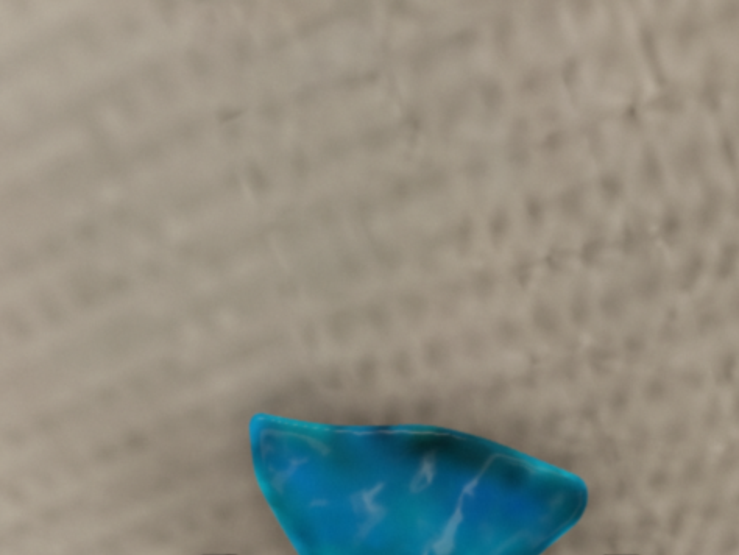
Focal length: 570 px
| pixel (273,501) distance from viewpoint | 0.117 m |
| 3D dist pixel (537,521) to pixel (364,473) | 0.038 m |
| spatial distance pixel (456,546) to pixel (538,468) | 0.023 m |
